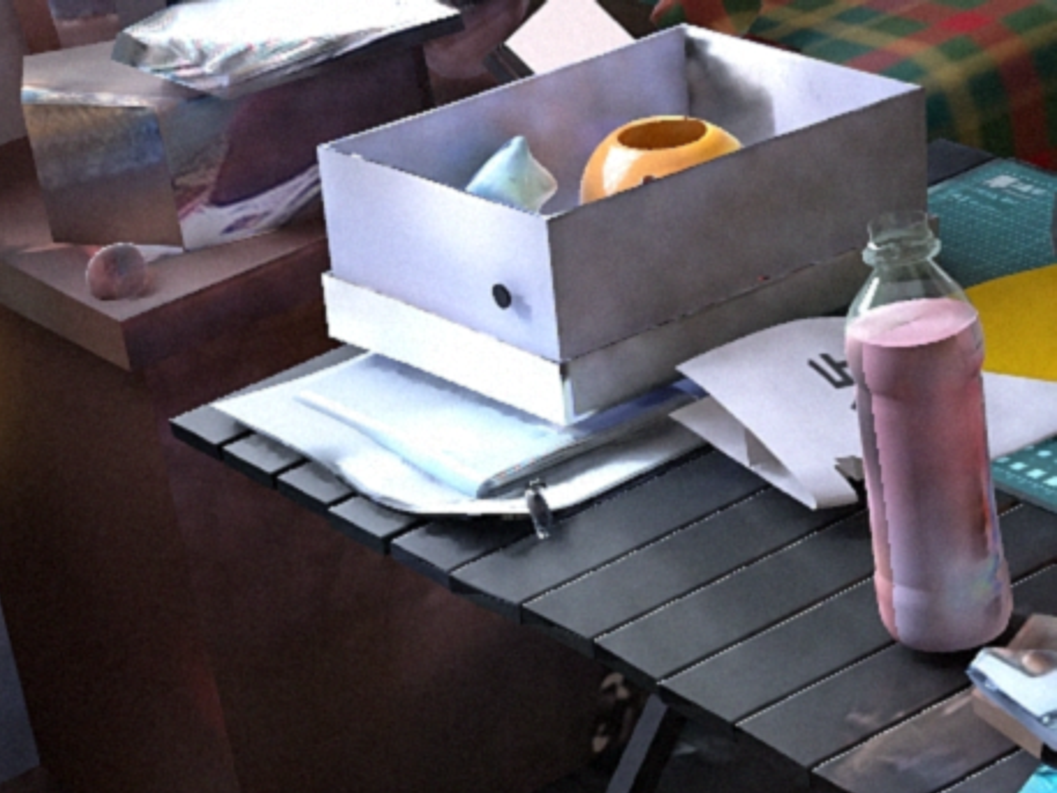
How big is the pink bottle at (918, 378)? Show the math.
Physical size ≈ 20.6 cm
Edges: (901, 210), (947, 651)
Size in the image = √((947 - 901)² + (651 - 210)²) = 443 px
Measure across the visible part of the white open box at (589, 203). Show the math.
Physical size ≈ 33.4 cm
Edges: (356, 282), (924, 91)
Size in the image = √((924 - 356)² + (282 - 91)²) = 599 px
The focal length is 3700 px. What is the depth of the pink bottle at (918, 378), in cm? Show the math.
Distance = focal length · physical size / size in the image = 3700 · 20.6 / 443 = 172.1 cm
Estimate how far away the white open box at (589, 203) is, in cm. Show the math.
Distance = focal length · physical size / size in the image = 3700 · 33.4 / 599 = 206.3 cm
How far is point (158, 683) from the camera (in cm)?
248.1
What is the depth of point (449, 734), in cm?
252.6
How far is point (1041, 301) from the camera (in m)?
2.000
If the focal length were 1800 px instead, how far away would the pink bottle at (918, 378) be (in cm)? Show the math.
Distance = focal length · physical size / size in the image = 1800 · 20.6 / 443 = 83.7 cm
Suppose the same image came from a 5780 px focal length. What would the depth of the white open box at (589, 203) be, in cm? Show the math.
Distance = focal length · physical size / size in the image = 5780 · 33.4 / 599 = 322.3 cm
